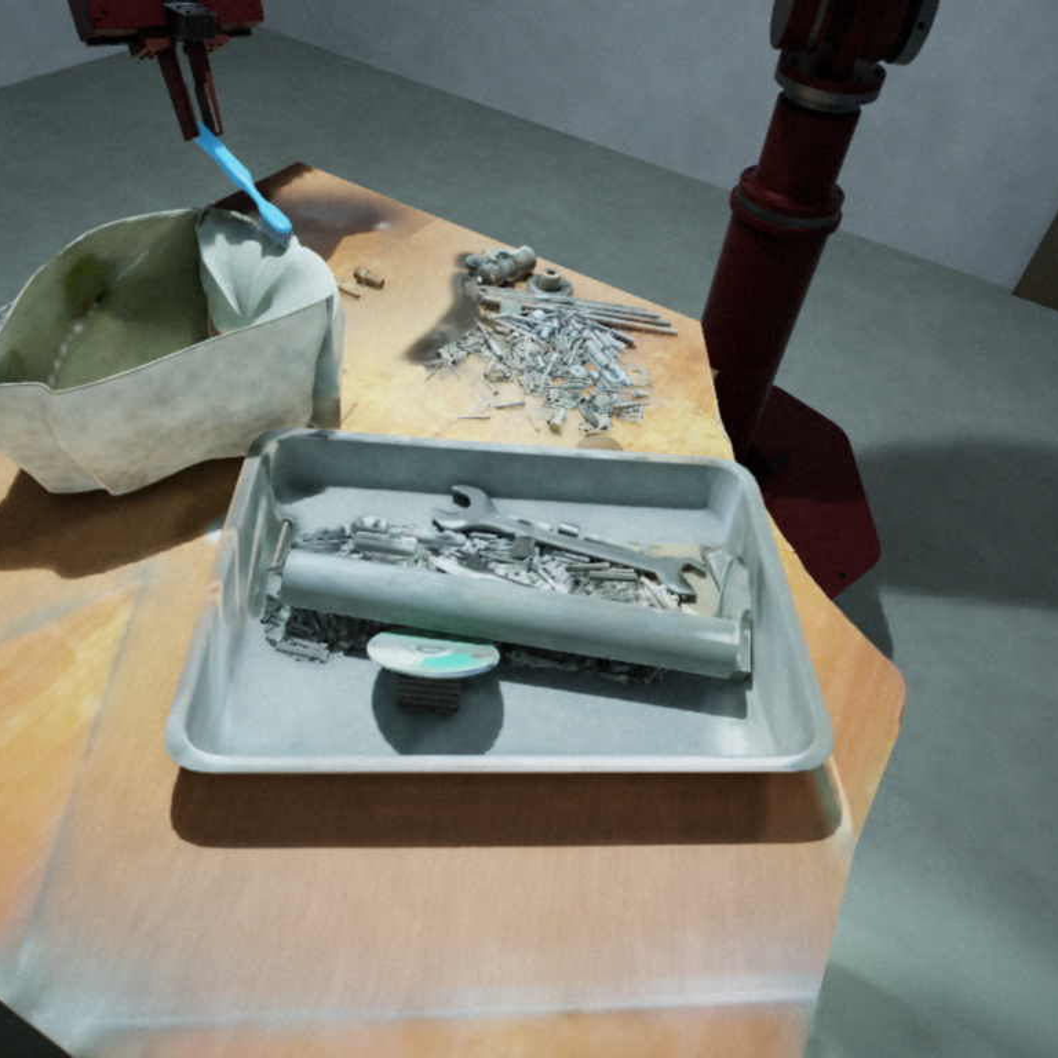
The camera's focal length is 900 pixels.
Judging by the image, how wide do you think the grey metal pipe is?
About 39 millimetres.
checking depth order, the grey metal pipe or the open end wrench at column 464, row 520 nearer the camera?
The grey metal pipe.
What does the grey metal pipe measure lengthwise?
I make the grey metal pipe about 309 millimetres.
